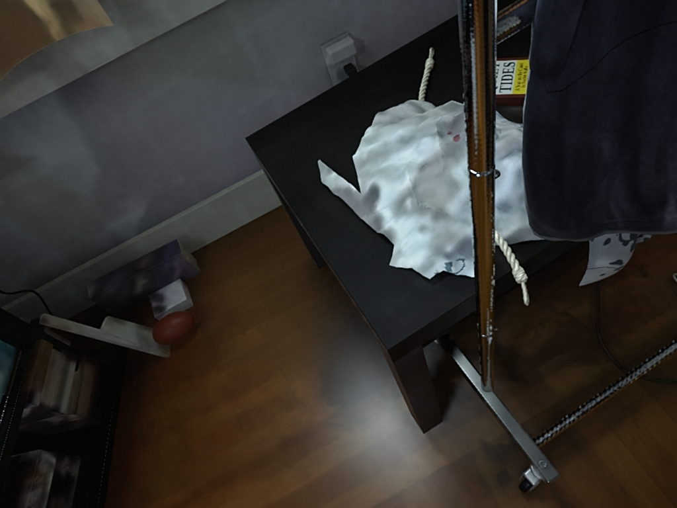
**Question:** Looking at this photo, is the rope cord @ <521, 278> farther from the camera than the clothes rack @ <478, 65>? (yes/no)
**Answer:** yes

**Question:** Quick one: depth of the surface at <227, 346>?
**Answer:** 125.4 cm

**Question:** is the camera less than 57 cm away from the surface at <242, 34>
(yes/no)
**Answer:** no

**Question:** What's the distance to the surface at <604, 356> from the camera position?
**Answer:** 100.5 cm

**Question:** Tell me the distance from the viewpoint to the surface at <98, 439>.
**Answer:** 117.2 cm

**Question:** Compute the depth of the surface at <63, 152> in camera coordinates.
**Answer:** 109.9 cm

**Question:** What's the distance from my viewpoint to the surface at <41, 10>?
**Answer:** 80.3 cm

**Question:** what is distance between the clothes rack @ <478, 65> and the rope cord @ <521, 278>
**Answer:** 39.4 cm

